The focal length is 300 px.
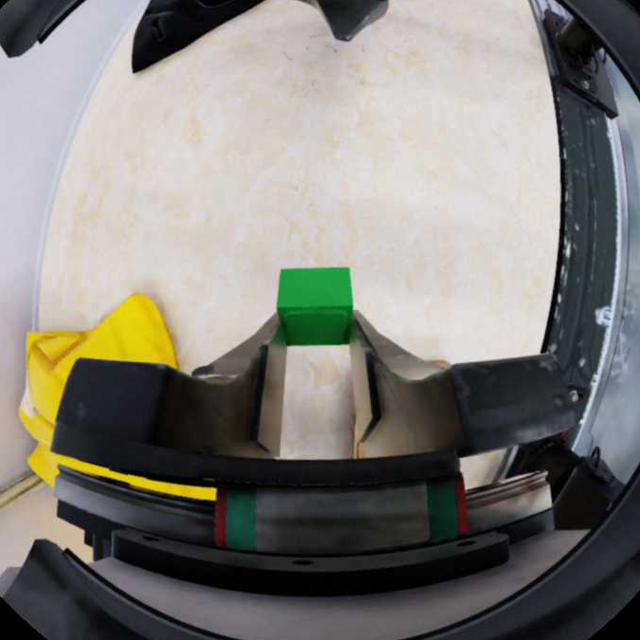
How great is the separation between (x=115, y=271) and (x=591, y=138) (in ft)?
2.203

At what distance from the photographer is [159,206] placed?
29.3 cm

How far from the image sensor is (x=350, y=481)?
0.095 feet

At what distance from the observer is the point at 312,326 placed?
5.11 inches

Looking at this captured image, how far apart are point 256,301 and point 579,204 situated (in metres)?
0.413

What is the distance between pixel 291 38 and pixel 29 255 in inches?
20.02

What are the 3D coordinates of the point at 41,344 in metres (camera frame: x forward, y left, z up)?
(0.289, 0.393, -0.043)

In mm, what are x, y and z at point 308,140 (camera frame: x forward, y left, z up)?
(273, 12, 187)

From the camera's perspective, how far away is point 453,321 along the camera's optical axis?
28.3 centimetres

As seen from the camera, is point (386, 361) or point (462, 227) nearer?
point (386, 361)

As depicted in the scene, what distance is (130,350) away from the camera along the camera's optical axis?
27.0cm

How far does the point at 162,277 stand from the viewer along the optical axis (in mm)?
301

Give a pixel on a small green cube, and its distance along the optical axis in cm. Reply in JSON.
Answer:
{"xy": [306, 301], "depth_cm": 12.2}

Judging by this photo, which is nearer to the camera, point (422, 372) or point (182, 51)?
point (422, 372)

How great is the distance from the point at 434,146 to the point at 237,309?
10.73 inches

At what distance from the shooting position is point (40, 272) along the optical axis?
0.327 metres

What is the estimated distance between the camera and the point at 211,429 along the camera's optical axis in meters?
0.054

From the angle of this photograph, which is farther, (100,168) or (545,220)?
(100,168)
